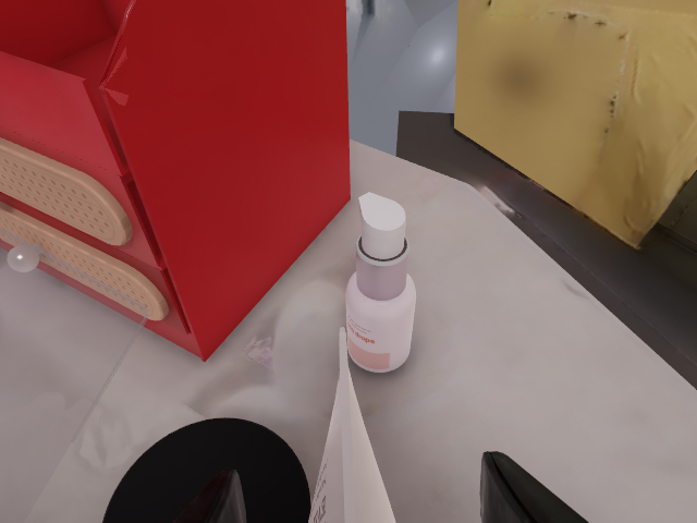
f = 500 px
lens-to-white squeeze tube distance: 10.1 centimetres
gripper line-up move for the white squeeze tube: 0.2 centimetres to the right / 0.8 centimetres down
the pale pink pump bottle at 368,299 distance (gripper tips): 16.4 centimetres
